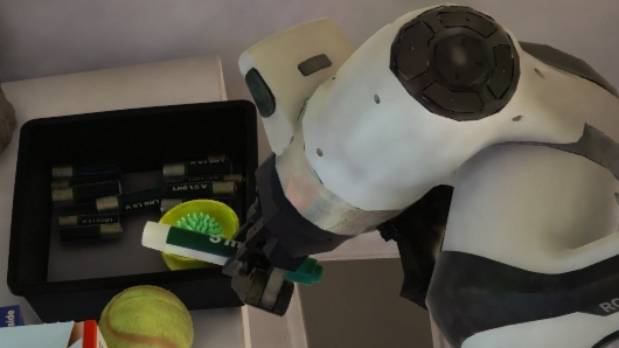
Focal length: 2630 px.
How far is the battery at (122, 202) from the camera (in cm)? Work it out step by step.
True size ≈ 5.0 cm
Edge pixels: (95, 208), (164, 194)
Size in pixels = sqrt((164 - 95)^2 + (208 - 194)^2) = 70 px
Distance = focal length * true size / size in pixels = 2630 * 5.0 / 70 = 187.9 cm
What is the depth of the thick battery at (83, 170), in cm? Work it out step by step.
True size ≈ 5.1 cm
Edge pixels: (51, 171), (121, 169)
Size in pixels = sqrt((121 - 51)^2 + (171 - 169)^2) = 70 px
Distance = focal length * true size / size in pixels = 2630 * 5.1 / 70 = 191.6 cm
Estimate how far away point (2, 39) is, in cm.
198.1
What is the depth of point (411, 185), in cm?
148.0
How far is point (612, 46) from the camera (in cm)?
203.7
